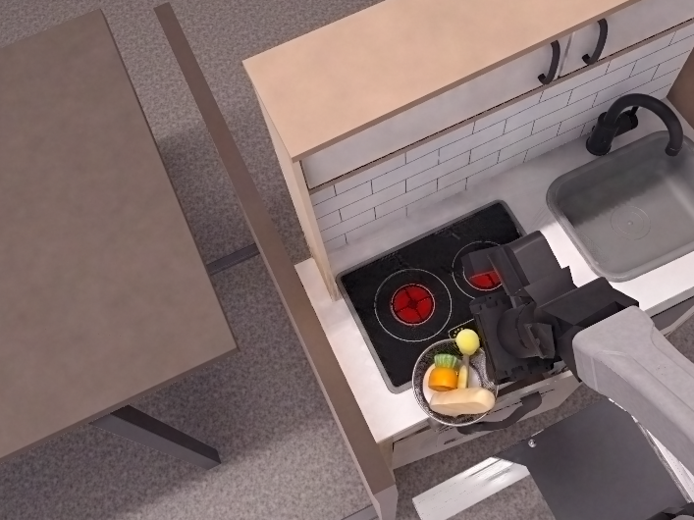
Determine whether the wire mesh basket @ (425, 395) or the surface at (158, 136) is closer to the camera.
wire mesh basket @ (425, 395)

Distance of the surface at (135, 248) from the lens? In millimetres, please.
1009

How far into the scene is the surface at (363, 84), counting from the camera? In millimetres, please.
560

